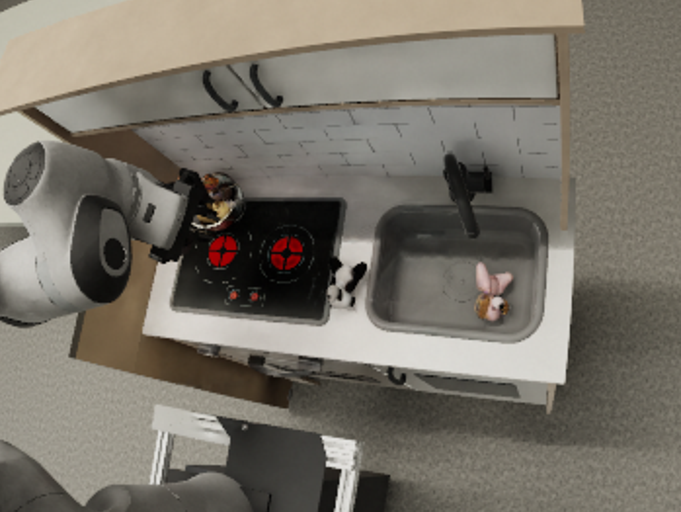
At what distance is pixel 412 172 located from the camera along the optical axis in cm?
84.9

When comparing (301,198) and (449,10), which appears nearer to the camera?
(449,10)

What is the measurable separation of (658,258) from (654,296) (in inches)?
3.76

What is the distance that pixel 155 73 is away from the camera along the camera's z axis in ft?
1.602

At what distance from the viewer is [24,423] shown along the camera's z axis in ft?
6.009

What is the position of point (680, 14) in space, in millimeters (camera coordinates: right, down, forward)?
(1036, -743, 1499)

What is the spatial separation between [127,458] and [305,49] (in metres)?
1.558

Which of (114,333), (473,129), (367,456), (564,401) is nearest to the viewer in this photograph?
(473,129)

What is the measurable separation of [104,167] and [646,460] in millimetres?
1266

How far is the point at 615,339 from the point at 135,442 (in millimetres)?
1379

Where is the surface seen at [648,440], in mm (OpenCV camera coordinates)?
(725, 412, 1201)

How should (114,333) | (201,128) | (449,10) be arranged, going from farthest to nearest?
(114,333)
(201,128)
(449,10)

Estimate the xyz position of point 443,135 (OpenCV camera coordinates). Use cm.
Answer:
(13.1, -15.2, 73.0)

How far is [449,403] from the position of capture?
1392mm

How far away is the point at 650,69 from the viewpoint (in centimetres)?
148.1

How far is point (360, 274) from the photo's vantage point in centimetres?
81.4

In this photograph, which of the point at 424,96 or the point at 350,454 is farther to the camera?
the point at 350,454

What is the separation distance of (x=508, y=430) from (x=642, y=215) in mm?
638

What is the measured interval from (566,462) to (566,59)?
3.592 ft

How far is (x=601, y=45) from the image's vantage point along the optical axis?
155.4cm

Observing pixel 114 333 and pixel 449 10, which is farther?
pixel 114 333

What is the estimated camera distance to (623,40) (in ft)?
5.042

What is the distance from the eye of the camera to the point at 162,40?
1.635 ft
